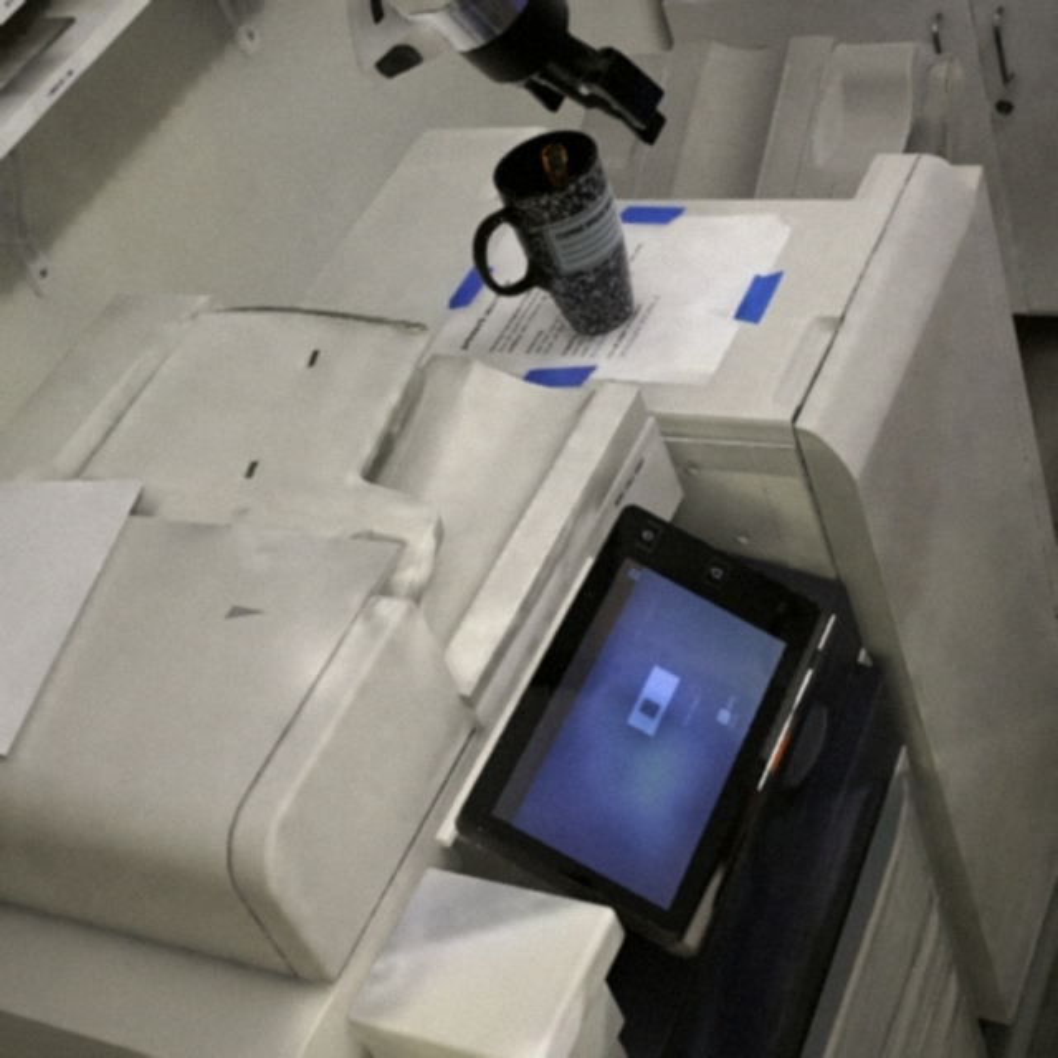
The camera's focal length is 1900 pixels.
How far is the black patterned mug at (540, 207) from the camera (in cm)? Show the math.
True size ≈ 15.4 cm
Edge pixels: (527, 139), (563, 322)
Size in pixels = √((563 - 527)² + (322 - 139)²) = 187 px
Distance from the camera = focal length · true size / size in pixels = 1900 · 15.4 / 187 = 156.5 cm
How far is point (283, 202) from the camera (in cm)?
204.9
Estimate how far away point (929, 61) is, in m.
1.781
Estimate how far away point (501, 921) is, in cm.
119.1
